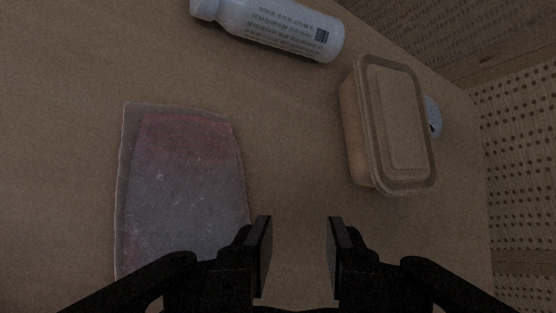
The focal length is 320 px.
The white bottle @ x=273, y=26 has a depth from the camera of 33 centimeters.
Along the camera's viewing axis, point x=282, y=312 is 8 centimeters out.
A string stretched from the white bottle @ x=273, y=26 to point x=282, y=312 would measure 30 centimeters.
Of point x=242, y=8 and point x=17, y=135, nearest the camera position is point x=17, y=135.
The 3D distance between point x=279, y=190 and point x=36, y=206 comes to 20 centimeters.
The distance from the camera to point x=370, y=305 is 7 centimeters.
Between point x=36, y=206 and point x=279, y=190, the one that lies farther from the camera is point x=279, y=190.
